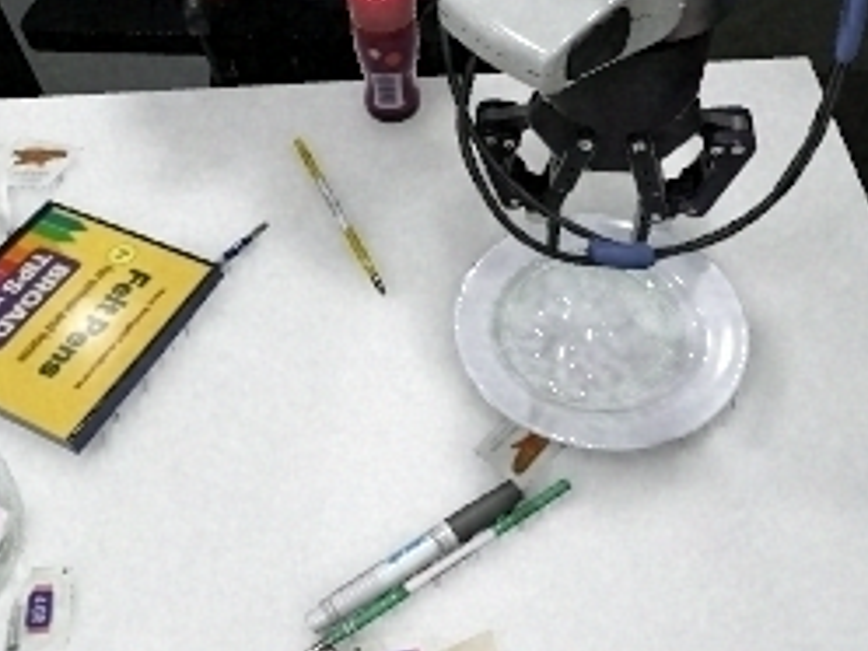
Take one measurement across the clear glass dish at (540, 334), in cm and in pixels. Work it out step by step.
Real size ~ 11.9 cm
Opposite edges: (493, 320), (682, 346)
Size in the image = sqrt((682 - 493)**2 + (346 - 320)**2) = 191 px
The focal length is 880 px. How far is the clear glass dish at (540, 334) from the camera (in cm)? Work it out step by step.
Depth = focal length * real size / size in the image = 880 * 11.9 / 191 = 54.8 cm
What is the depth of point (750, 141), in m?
0.42
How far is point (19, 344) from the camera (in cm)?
58.9
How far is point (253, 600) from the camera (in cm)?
48.9
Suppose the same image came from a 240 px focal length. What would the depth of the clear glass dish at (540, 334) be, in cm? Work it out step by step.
Depth = focal length * real size / size in the image = 240 * 11.9 / 191 = 15.0 cm
